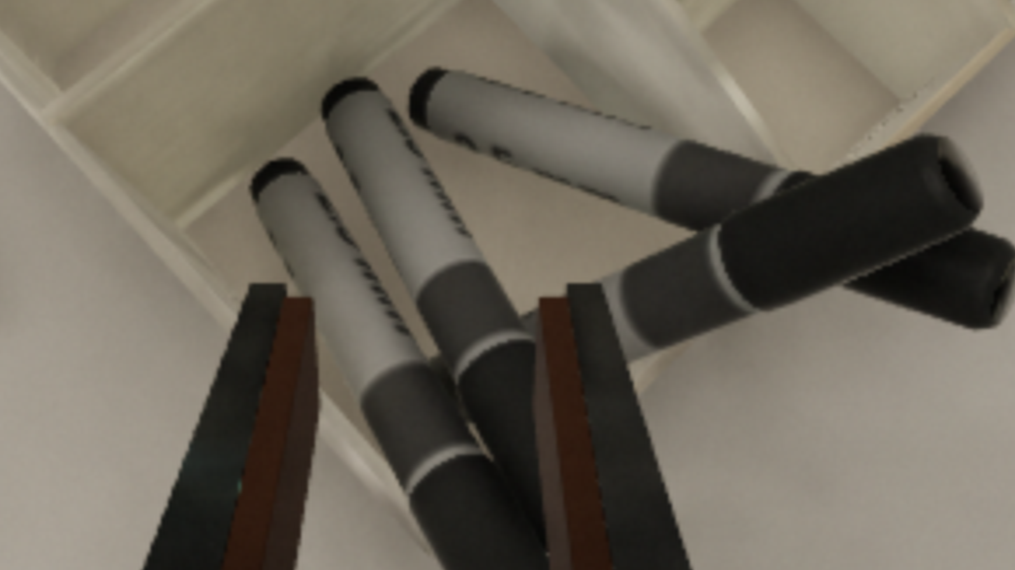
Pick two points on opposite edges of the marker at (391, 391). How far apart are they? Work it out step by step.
Actual span ≈ 1.7 cm
Opposite edges: (360, 409), (433, 368)
Span in pixels = √((433 − 360)² + (409 − 368)²) = 84 px
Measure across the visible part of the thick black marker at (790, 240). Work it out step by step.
Actual span ≈ 1.9 cm
Opposite edges: (771, 195), (813, 296)
Span in pixels = √((813 − 771)² + (296 − 195)²) = 109 px
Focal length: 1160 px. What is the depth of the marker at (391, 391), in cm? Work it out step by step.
Distance from the camera = focal length × actual span ÷ span in pixels = 1160 × 1.7 ÷ 84 = 23.5 cm
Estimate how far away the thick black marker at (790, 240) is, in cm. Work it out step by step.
Distance from the camera = focal length × actual span ÷ span in pixels = 1160 × 1.9 ÷ 109 = 20.2 cm
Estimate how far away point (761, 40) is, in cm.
30.3
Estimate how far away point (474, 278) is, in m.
0.236
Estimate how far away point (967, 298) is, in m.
0.196
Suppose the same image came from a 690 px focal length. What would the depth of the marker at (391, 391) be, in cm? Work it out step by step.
Distance from the camera = focal length × actual span ÷ span in pixels = 690 × 1.7 ÷ 84 = 14.0 cm
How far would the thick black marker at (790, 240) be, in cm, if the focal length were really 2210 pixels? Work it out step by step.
Distance from the camera = focal length × actual span ÷ span in pixels = 2210 × 1.9 ÷ 109 = 38.5 cm
